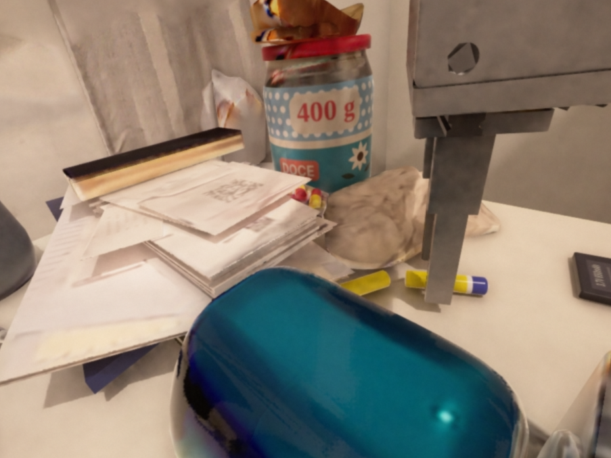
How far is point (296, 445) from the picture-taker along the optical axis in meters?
0.066

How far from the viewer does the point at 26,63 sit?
26.9 cm

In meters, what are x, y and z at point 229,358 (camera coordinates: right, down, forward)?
(-0.022, 0.037, 0.085)

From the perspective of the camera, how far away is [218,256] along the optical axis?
13.0cm

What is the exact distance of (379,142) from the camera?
879 millimetres

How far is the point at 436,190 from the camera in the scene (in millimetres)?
130

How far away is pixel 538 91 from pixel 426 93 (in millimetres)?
20

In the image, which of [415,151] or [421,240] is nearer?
[421,240]

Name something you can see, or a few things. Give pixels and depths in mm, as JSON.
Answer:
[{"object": "board eraser", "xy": [107, 170], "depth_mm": 204}, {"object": "receipt", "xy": [210, 192], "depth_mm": 181}]

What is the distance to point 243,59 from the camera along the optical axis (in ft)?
1.133

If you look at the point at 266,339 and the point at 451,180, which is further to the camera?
the point at 451,180

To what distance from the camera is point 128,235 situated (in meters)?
0.154

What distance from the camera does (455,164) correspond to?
0.123m

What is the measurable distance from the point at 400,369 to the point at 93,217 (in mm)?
226

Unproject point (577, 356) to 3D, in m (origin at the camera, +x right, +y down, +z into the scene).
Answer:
(0.123, 0.058, 0.143)

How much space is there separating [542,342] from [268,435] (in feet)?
0.481

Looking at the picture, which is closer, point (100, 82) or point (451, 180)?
point (451, 180)
